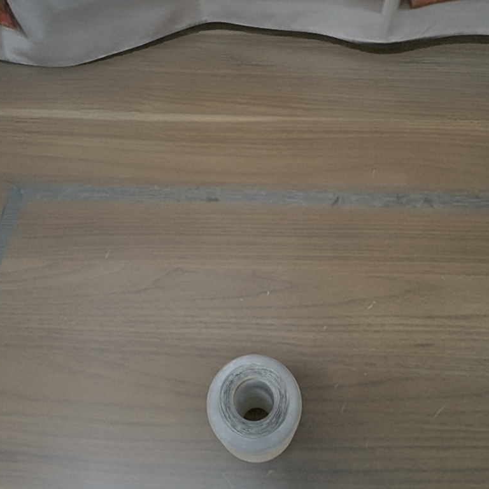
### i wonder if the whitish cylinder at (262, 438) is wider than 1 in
Yes

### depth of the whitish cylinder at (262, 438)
204 mm

